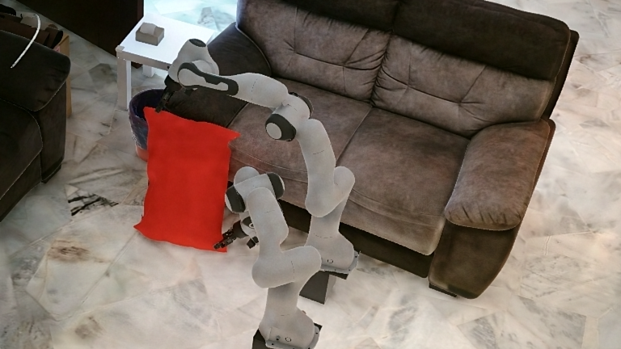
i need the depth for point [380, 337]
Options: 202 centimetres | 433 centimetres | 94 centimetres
433 centimetres
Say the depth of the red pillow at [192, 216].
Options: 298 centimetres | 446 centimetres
446 centimetres
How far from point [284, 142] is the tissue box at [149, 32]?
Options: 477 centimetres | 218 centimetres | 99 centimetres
99 centimetres
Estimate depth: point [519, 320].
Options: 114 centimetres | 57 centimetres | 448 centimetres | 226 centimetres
448 centimetres
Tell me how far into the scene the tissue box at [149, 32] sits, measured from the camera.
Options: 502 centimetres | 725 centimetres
502 centimetres
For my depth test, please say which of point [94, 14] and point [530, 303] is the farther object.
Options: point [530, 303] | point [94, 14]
point [94, 14]
